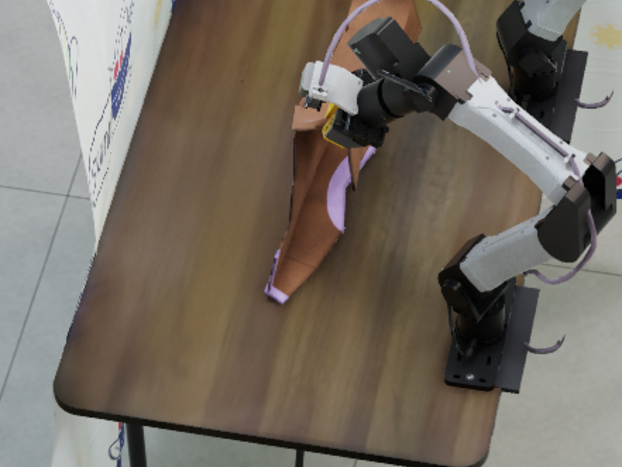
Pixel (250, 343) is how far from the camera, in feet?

Maybe 14.5 feet.

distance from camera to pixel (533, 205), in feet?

Roughly 15.0 feet from the viewpoint.

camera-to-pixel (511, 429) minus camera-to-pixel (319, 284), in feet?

It's 2.5 feet farther away.

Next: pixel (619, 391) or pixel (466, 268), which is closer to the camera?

Pixel (466, 268), it seems.

